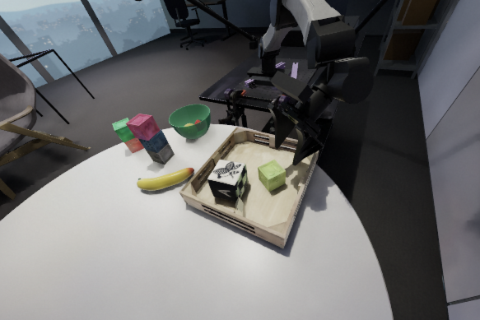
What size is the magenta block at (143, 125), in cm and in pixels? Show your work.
Physical size ≈ 7.6 cm
Edge pixels: (136, 115), (151, 137)
Apparent size = √((151 − 136)² + (137 − 115)²) = 27 px
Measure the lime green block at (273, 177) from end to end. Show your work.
Physical size ≈ 7.3 cm
Edge pixels: (266, 162), (278, 187)
Apparent size = √((278 − 266)² + (187 − 162)²) = 28 px
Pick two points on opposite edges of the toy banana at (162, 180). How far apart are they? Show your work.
Physical size ≈ 15.4 cm
Edge pixels: (137, 186), (190, 174)
Apparent size = √((190 − 137)² + (186 − 174)²) = 54 px
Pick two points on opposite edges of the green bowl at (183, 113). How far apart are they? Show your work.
Physical size ≈ 15.1 cm
Edge pixels: (168, 121), (210, 121)
Apparent size = 210 − 168 = 42 px
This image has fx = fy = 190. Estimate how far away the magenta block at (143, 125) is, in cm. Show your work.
Depth = focal length × physical size / apparent size = 190 × 7.6 / 27 = 53.5 cm
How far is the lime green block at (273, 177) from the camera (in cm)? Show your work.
Depth = focal length × physical size / apparent size = 190 × 7.3 / 28 = 49.5 cm
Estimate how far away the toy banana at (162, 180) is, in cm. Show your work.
Depth = focal length × physical size / apparent size = 190 × 15.4 / 54 = 54.2 cm
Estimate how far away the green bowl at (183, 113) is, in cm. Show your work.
Depth = focal length × physical size / apparent size = 190 × 15.1 / 42 = 68.3 cm
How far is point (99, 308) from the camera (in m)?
0.371
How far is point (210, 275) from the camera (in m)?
0.387
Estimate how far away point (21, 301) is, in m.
0.396
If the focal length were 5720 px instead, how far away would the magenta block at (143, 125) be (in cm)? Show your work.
Depth = focal length × physical size / apparent size = 5720 × 7.6 / 27 = 1610.1 cm
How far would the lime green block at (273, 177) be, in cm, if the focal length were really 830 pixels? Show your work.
Depth = focal length × physical size / apparent size = 830 × 7.3 / 28 = 216.4 cm
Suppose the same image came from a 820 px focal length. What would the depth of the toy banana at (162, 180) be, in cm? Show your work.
Depth = focal length × physical size / apparent size = 820 × 15.4 / 54 = 233.9 cm
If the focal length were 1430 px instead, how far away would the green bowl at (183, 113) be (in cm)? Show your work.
Depth = focal length × physical size / apparent size = 1430 × 15.1 / 42 = 514.1 cm
